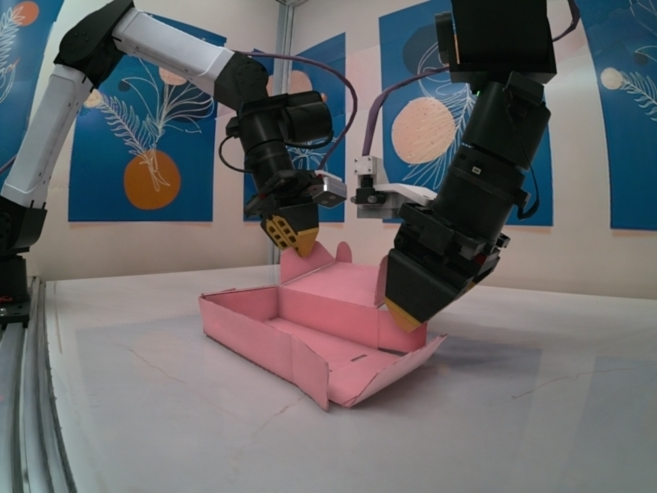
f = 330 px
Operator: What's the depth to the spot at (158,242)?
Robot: 80.3 centimeters.
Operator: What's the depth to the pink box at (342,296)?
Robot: 33.4 centimeters.
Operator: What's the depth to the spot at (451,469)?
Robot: 12.6 centimeters.
